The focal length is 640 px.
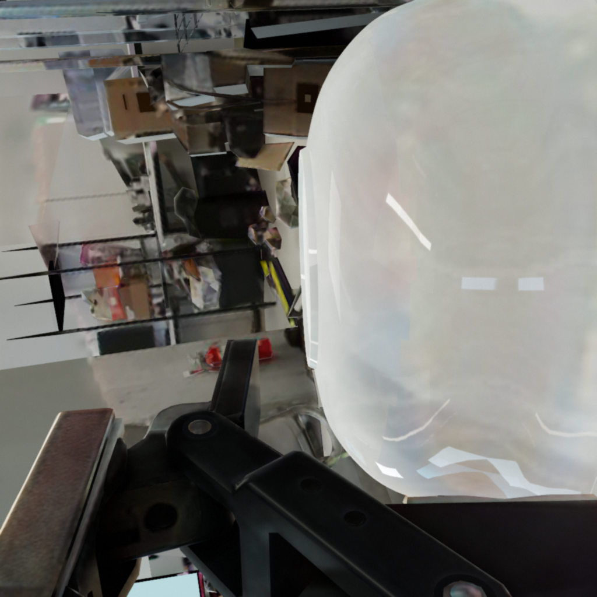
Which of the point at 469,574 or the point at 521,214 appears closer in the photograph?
the point at 469,574

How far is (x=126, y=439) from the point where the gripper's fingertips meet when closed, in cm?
164.0

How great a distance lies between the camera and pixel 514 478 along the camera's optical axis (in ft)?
0.539

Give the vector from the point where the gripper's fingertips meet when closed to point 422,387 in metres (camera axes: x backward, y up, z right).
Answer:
(0.017, -0.009, -0.003)

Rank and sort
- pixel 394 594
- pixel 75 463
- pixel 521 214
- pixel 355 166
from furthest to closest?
pixel 355 166, pixel 521 214, pixel 75 463, pixel 394 594

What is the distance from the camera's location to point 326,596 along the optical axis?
0.268 feet

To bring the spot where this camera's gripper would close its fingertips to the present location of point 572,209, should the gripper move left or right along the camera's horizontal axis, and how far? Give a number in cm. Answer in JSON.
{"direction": "right", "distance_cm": 2.6}

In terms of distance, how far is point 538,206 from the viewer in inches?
5.49

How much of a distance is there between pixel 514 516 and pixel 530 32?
11.3 centimetres

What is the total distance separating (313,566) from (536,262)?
80 millimetres

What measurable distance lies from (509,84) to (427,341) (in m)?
0.062

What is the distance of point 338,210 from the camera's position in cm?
16.8

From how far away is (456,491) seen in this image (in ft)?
0.585

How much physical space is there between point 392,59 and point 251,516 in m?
0.121

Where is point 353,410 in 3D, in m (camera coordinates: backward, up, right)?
(-0.179, -0.031, 0.015)

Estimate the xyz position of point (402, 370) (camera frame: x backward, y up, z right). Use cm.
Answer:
(-15.7, -1.8, 2.5)

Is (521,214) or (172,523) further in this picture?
(521,214)

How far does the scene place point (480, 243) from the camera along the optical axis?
0.468 ft

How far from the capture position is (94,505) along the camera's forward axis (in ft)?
0.309

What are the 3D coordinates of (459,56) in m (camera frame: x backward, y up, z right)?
(-0.155, 0.058, 0.039)

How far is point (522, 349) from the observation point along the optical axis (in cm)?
14.4

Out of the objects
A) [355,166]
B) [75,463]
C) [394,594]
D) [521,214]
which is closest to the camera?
[394,594]

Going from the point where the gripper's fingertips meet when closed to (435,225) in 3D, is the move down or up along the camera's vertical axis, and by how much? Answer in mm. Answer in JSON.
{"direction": "up", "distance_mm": 29}

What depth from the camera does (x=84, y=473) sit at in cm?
9.6

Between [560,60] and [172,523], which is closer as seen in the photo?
[172,523]

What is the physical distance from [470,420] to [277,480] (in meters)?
0.077

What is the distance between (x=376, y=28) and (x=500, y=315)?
93 millimetres
